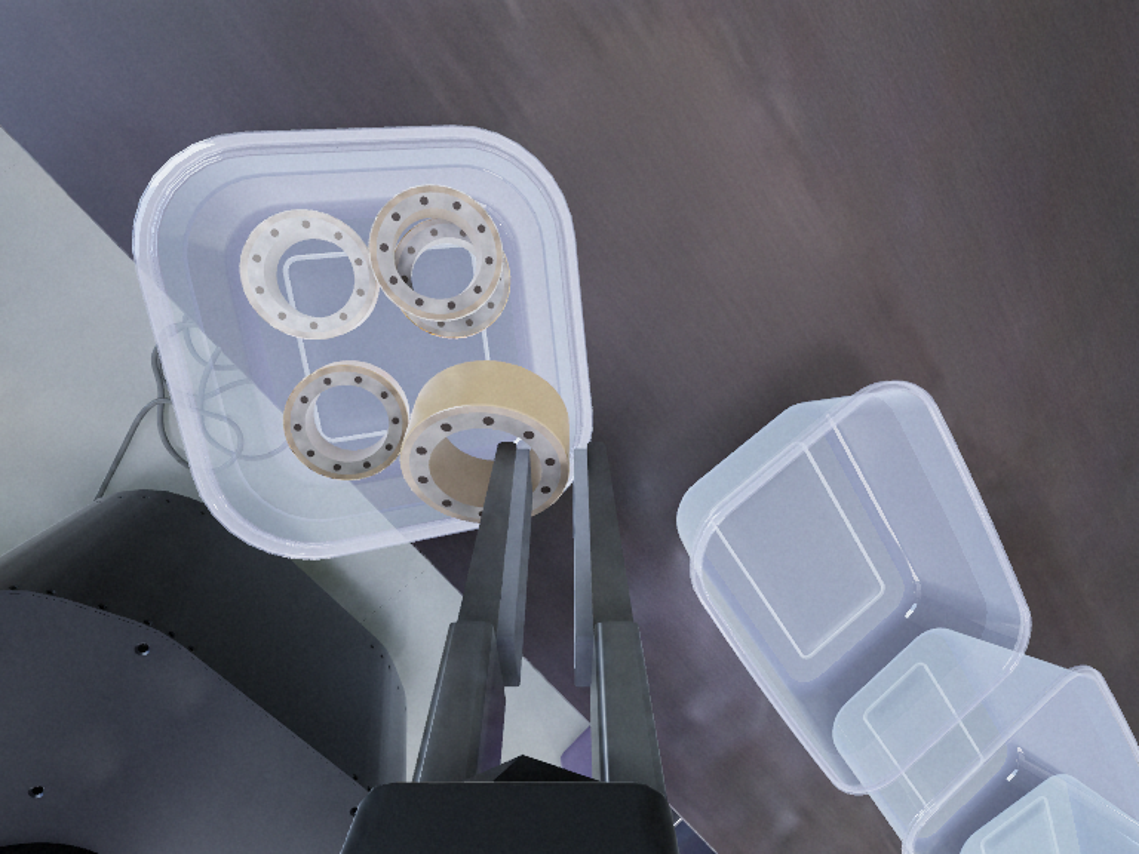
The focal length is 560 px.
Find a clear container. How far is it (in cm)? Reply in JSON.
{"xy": [813, 527], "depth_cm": 27.7}
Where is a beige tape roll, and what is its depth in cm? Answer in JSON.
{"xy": [478, 227], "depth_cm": 17.5}
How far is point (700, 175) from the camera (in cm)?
23.0
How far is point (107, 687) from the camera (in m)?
0.51
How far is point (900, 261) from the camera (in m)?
0.26
